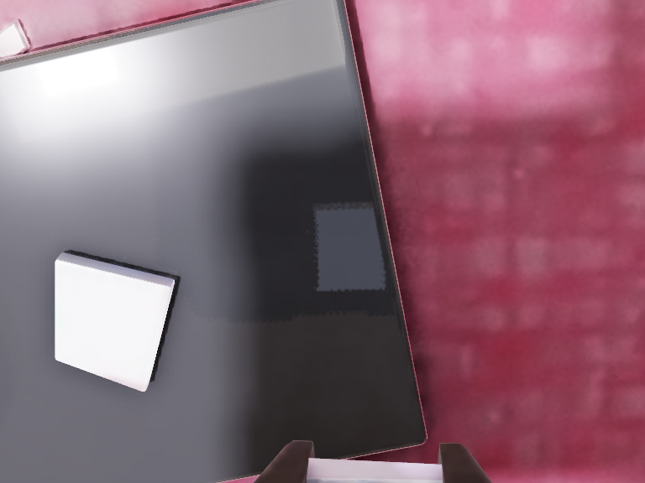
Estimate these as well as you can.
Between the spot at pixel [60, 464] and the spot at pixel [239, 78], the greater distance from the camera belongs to the spot at pixel [60, 464].
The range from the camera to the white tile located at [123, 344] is 0.152 m.
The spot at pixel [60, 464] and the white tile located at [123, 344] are 0.029 m apart.
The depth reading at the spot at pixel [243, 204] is 0.148 m.
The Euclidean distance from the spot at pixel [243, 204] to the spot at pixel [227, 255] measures 0.009 m.
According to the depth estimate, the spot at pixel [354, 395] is 0.160 m from the camera.
